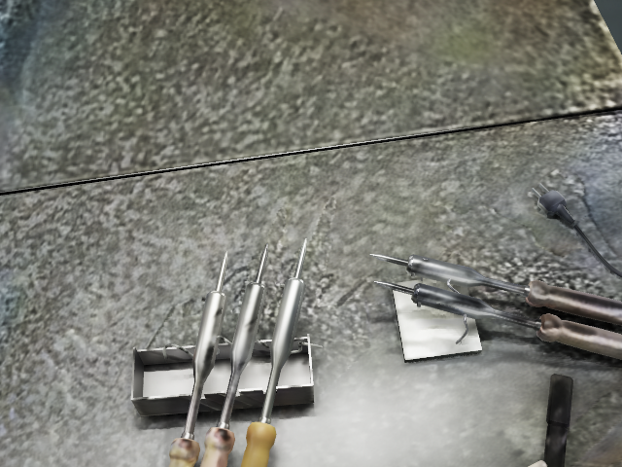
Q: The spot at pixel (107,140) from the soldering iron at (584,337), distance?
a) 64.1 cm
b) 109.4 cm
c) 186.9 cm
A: a
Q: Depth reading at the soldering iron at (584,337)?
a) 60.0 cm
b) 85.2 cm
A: b
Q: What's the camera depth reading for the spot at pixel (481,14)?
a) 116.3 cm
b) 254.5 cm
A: a
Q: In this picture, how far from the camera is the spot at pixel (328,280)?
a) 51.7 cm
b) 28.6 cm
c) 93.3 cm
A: c
